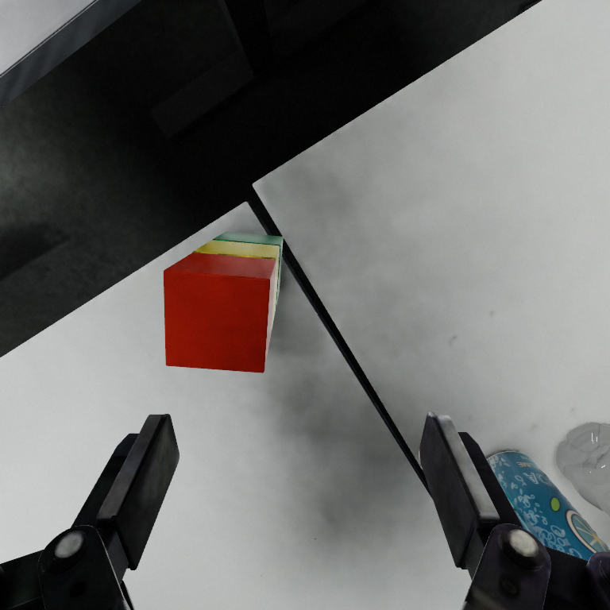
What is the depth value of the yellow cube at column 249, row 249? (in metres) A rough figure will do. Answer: 0.24 metres.
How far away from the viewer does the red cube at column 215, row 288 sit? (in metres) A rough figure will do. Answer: 0.17 metres.
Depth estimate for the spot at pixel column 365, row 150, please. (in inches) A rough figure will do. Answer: 11 inches.
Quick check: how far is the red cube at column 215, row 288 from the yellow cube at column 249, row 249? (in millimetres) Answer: 71 millimetres.
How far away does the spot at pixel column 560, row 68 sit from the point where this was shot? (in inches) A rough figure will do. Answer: 11 inches.
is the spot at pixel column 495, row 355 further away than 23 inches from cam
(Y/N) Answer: N.
